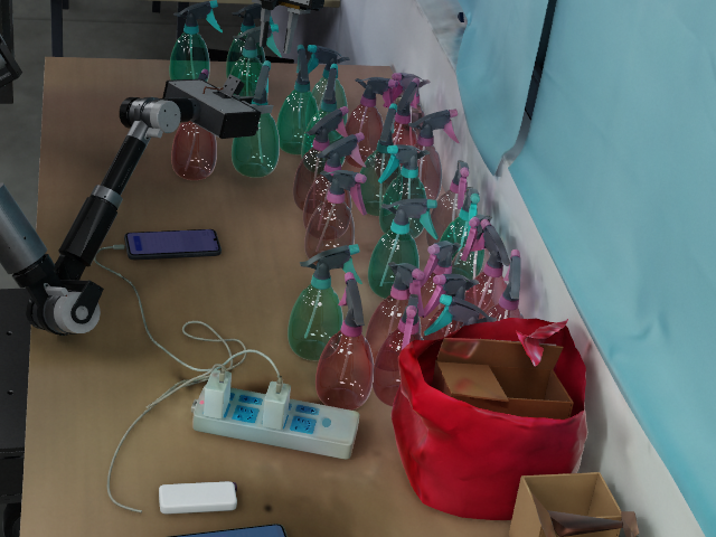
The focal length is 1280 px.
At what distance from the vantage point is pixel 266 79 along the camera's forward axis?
2.28m

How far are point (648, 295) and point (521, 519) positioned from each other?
13.58 inches

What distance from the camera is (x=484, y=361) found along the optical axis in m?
1.77

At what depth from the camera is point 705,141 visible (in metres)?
1.57

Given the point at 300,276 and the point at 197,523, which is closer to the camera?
the point at 197,523

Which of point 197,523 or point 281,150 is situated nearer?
point 197,523

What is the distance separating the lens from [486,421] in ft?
5.48

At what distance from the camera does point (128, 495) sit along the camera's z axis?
1.74 meters

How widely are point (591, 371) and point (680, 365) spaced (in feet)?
0.61

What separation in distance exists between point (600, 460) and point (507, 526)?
0.514 ft

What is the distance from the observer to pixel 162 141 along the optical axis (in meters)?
2.55

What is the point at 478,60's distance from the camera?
2.44m

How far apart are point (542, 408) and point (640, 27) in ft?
1.75

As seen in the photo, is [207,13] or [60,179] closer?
[60,179]

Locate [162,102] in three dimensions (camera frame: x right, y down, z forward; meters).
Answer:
(-0.304, -0.259, 2.003)

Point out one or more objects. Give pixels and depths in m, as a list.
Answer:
- white power strip [302,426]: 1.848 m
- white charger [278,393]: 1.821 m

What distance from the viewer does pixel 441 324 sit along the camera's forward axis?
1886 mm

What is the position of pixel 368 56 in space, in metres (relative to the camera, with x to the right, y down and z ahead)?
(0.026, -0.528, 3.193)
